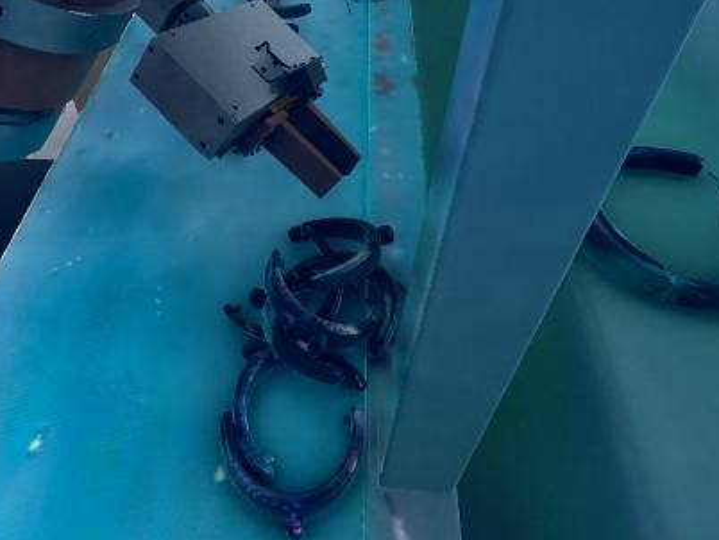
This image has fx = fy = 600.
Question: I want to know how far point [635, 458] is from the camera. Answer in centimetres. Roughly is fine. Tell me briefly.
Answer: Depth: 41cm.

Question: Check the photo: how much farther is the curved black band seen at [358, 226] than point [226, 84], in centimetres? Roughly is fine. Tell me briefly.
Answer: Approximately 8cm.

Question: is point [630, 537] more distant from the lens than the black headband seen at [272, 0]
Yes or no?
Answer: No

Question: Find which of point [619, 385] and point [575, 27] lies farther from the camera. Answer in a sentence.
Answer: Point [619, 385] is farther.

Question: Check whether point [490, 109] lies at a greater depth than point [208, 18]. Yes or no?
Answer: No

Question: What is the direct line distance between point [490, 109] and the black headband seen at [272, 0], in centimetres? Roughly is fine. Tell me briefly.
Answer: Close to 62cm.

